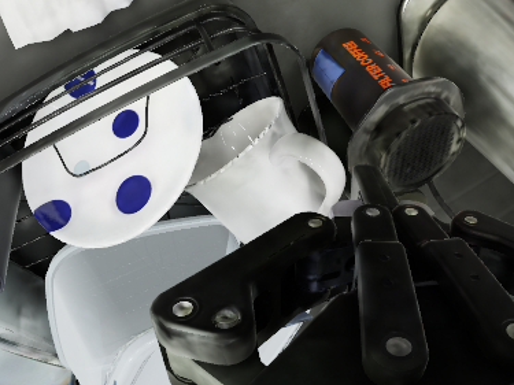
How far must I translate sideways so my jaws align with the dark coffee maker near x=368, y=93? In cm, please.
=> For the dark coffee maker near x=368, y=93: 2.9 cm right.
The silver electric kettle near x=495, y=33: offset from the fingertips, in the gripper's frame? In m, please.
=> Using the gripper's own axes, the move from the fingertips to the silver electric kettle near x=495, y=33 is 0.140 m right, 0.057 m up and 0.161 m forward.
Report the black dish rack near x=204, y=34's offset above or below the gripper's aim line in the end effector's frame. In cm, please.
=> For the arm to point straight at the black dish rack near x=204, y=34, its up/down shift in the gripper's frame is 5.4 cm up.
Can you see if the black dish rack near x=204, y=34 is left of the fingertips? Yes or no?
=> Yes
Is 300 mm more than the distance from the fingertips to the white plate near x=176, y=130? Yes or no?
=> Yes
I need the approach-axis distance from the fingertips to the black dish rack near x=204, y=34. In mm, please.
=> That'd be 81 mm.
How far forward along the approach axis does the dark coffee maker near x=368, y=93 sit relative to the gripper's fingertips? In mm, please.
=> Looks like 136 mm.
